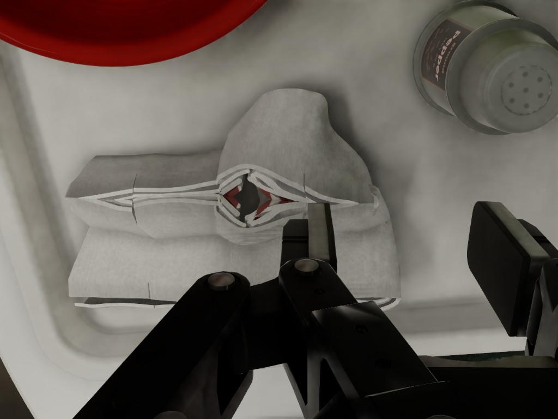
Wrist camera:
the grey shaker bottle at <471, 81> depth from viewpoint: 0.185 m
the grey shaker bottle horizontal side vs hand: right
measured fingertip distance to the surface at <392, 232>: 0.082 m
